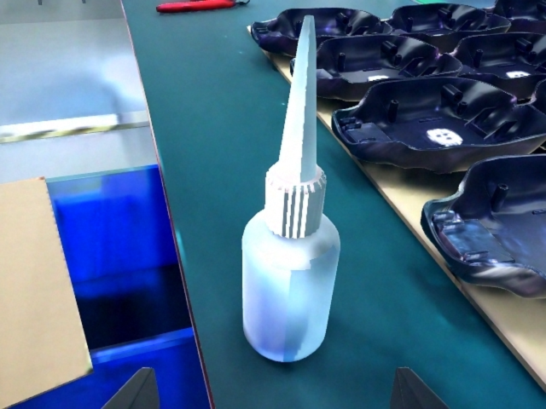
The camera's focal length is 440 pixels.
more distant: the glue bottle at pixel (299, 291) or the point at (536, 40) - The point at (536, 40).
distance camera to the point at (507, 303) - 7.4 inches.
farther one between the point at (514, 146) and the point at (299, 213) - The point at (514, 146).
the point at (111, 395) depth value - 25.7 inches.
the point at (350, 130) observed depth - 10.6 inches.
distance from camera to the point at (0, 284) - 25.8 inches.
